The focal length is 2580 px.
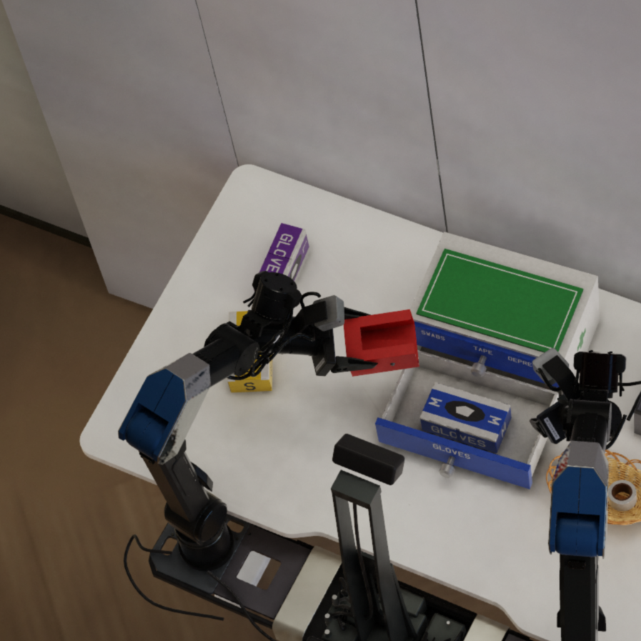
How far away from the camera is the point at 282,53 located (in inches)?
159.58

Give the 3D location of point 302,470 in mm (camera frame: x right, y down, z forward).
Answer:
(-29, 239, 4120)

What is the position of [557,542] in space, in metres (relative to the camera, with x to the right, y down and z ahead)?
(0.331, 0.309, 3.606)

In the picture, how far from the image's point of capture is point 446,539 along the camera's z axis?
13.231 ft

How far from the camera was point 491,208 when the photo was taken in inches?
164.20

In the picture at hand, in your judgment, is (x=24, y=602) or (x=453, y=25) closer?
(x=453, y=25)

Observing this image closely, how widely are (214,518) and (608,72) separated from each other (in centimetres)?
93.8

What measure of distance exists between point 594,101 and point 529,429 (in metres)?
0.600

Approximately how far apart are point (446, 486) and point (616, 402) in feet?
0.998

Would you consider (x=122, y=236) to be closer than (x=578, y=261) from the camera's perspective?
No

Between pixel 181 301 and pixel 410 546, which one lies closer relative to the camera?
pixel 410 546

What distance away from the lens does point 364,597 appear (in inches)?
155.47

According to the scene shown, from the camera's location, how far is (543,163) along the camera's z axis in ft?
13.037

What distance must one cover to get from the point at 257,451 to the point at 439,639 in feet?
1.382

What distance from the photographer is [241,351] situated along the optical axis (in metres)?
3.826

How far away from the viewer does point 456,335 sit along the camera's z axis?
404.9 centimetres

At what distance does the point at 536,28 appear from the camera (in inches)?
144.22
